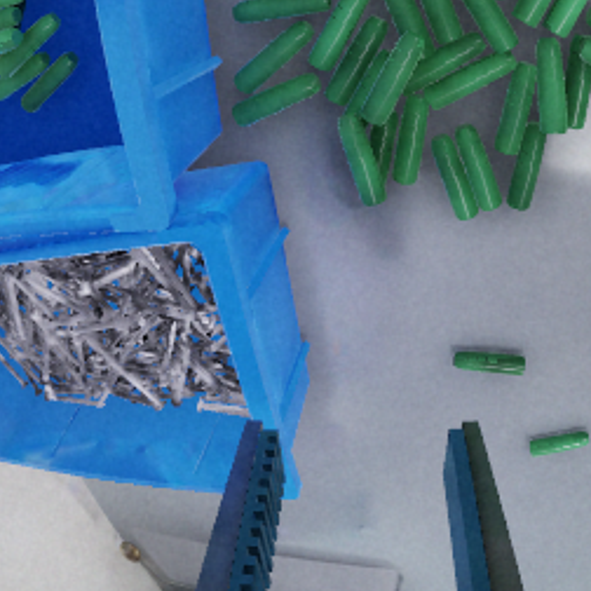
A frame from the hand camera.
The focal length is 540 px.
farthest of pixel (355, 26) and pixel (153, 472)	pixel (153, 472)
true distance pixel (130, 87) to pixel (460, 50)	7.4cm
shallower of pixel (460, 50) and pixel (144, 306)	pixel (460, 50)
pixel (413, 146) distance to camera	13.1cm
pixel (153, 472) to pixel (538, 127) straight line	16.3cm
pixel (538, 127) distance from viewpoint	12.0cm
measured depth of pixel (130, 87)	9.4cm
